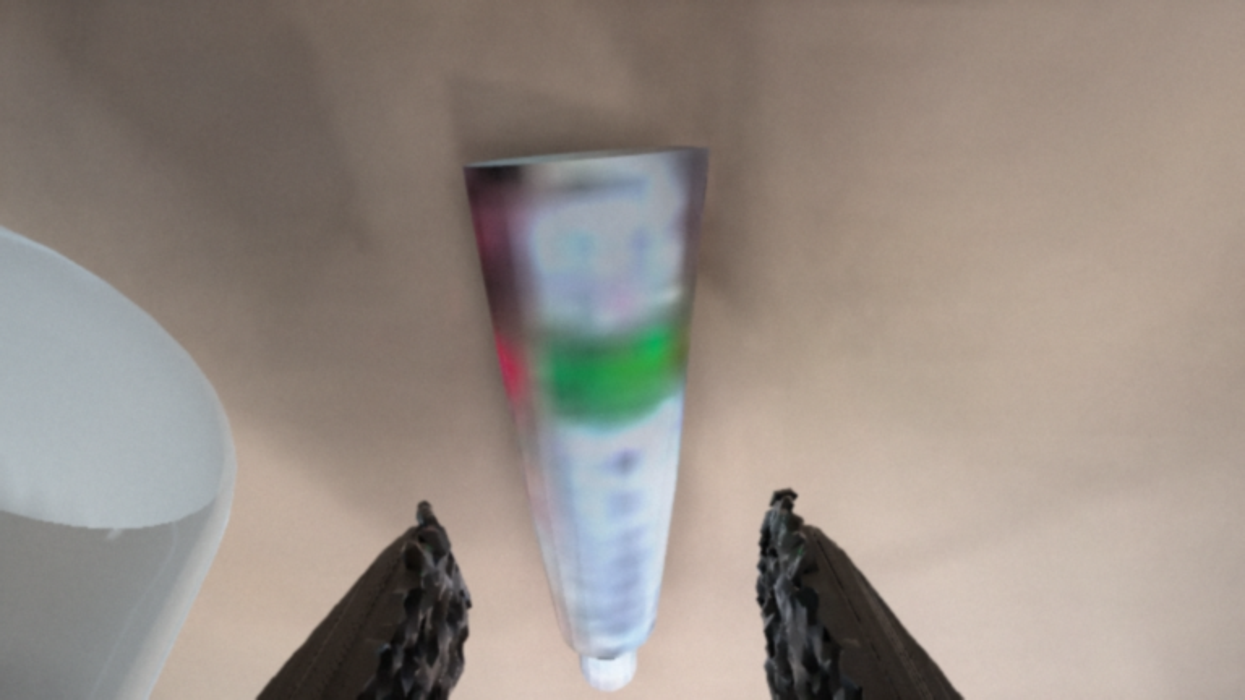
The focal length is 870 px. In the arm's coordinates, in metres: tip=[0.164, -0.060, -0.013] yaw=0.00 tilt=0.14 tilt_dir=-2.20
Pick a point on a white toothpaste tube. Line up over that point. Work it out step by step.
White toothpaste tube: pixel (611, 273)
Spot straight below the gripper: (626, 441)
Offset right in the image ≈ -0.002 m
Offset up in the image ≈ 0.024 m
Image right, in the arm's axes = (cos(yaw), sin(yaw)) = (cos(0.00), sin(0.00)) = (1.000, 0.000)
Image up, in the arm's axes = (-sin(yaw), cos(yaw)) = (0.000, 1.000)
Move = offset right × image right + offset up × image up = -0.002 × (1.000, 0.000) + 0.024 × (0.000, 1.000) = (-0.002, 0.024) m
Target = tip + move = (0.164, -0.060) + (-0.002, 0.024) = (0.162, -0.036) m
Distance to move = √((-0.002)² + 0.024²) = 0.024 m
Lined up to begin with (within 0.02 m)? 0.024 ≥ 0.02, so no
